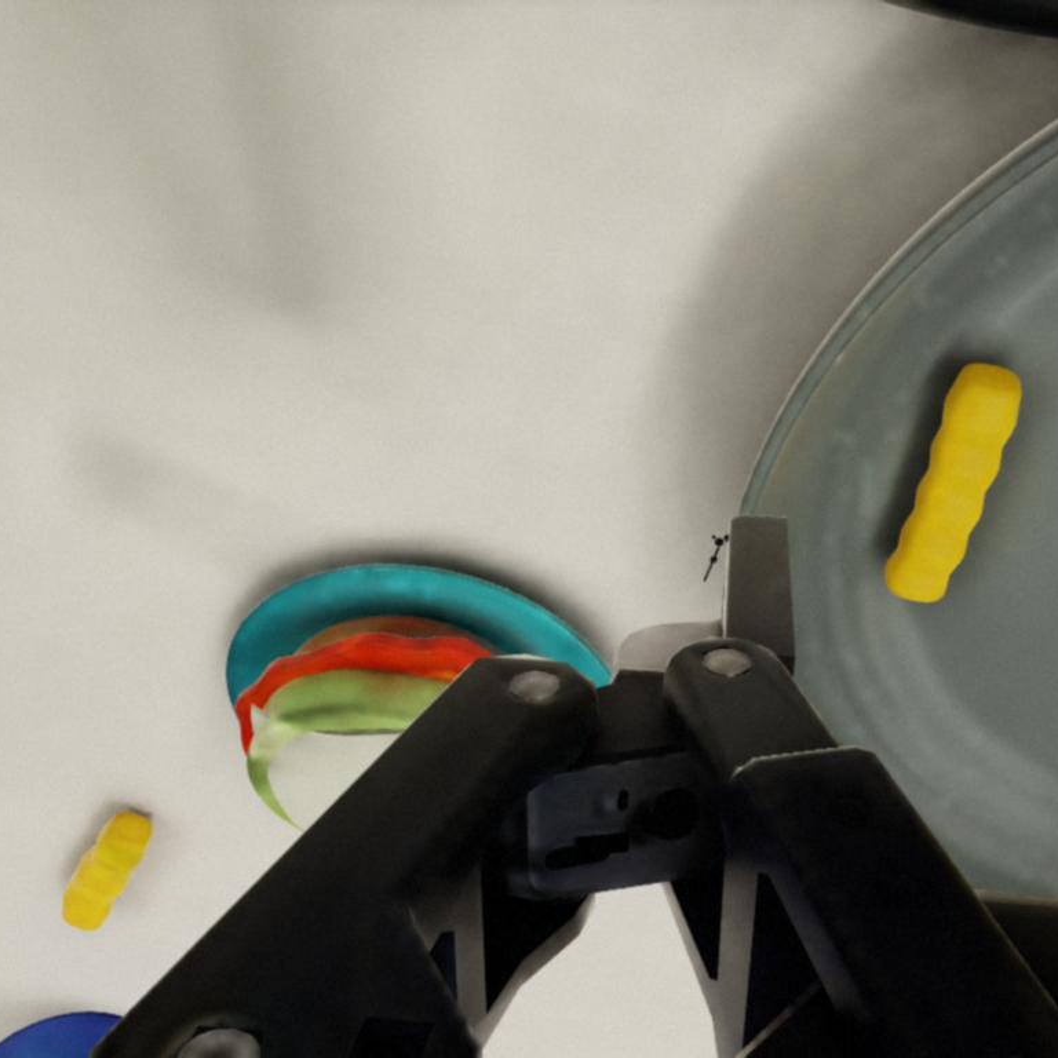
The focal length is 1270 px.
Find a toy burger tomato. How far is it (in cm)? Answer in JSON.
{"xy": [407, 650], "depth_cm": 27.7}
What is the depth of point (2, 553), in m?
0.302
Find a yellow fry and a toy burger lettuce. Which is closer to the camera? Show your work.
Yellow fry: at (956, 473), depth ≈ 23.9 cm
Toy burger lettuce: at (338, 689), depth ≈ 27.8 cm
Depths: 23.9 < 27.8
Closer: yellow fry
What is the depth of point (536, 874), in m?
0.120
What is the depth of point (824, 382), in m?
0.213
